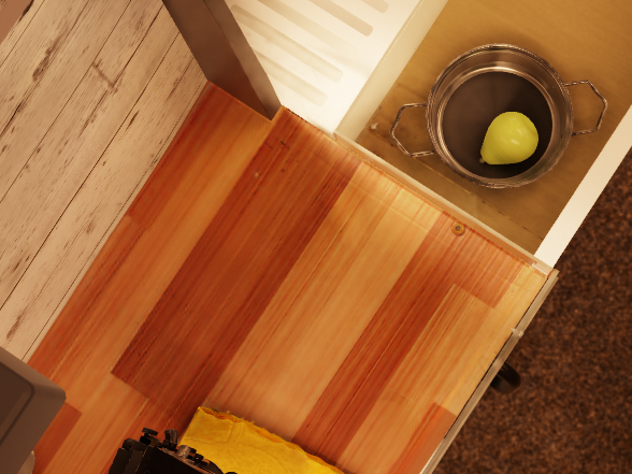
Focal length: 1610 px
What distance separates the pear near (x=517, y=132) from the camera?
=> 107.6 cm.
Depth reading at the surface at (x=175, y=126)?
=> 101.4 cm.
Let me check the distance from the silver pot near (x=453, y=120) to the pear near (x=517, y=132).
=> 5.6 cm.
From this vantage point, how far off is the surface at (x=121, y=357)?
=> 100.7 cm.
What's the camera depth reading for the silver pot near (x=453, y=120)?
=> 111.5 cm.
